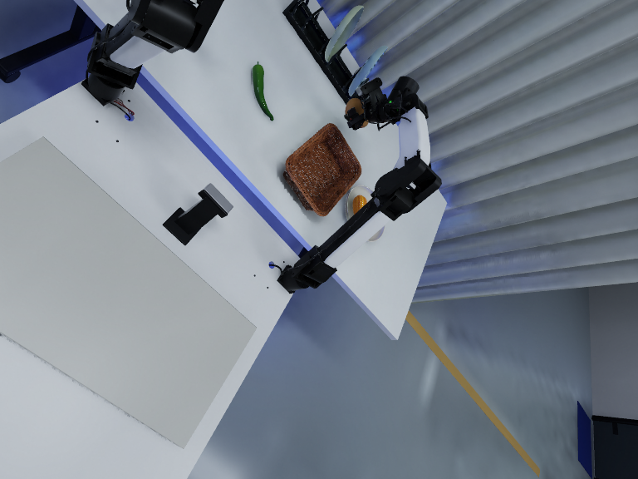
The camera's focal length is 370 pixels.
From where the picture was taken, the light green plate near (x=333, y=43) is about 113.4 cm away.
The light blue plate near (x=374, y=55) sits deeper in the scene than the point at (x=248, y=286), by 26.4 cm.
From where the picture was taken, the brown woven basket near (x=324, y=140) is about 115.7 cm away.
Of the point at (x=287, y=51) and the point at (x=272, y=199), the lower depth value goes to the point at (x=272, y=199).
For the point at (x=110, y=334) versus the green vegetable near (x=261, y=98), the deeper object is the green vegetable near (x=261, y=98).
